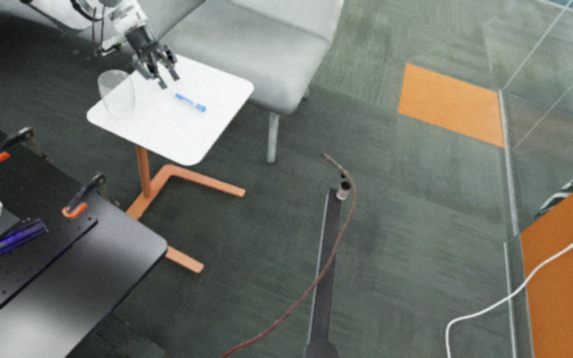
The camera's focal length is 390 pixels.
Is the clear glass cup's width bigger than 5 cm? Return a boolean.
True

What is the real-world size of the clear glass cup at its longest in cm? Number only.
12.5

